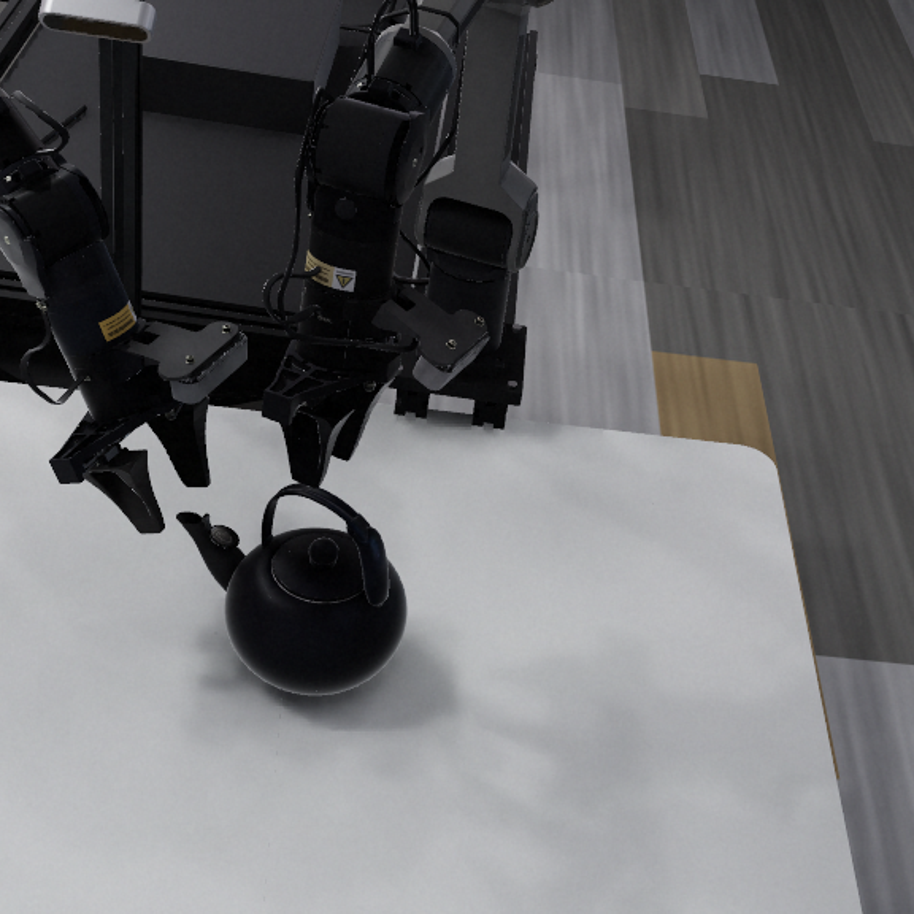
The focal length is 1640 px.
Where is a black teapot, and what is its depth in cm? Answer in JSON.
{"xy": [278, 641], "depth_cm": 117.3}
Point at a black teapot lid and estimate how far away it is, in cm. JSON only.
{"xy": [321, 573], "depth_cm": 119.3}
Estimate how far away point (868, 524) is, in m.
2.724
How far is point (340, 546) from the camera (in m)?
1.221
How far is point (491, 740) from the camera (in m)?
1.217
